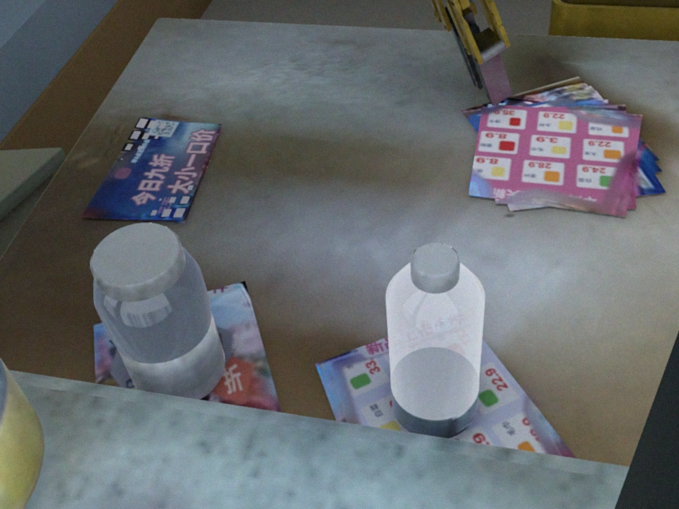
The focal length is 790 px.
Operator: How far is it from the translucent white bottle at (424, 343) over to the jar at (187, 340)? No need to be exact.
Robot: 6 inches
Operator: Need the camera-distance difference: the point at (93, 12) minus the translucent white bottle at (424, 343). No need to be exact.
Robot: 56 inches
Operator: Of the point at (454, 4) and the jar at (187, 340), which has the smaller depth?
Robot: the jar at (187, 340)
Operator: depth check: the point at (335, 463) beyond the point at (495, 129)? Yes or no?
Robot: no
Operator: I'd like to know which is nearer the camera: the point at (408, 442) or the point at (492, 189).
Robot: the point at (408, 442)
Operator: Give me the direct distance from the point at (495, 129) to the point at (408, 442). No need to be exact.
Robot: 18 inches
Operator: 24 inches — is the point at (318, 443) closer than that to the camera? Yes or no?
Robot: yes
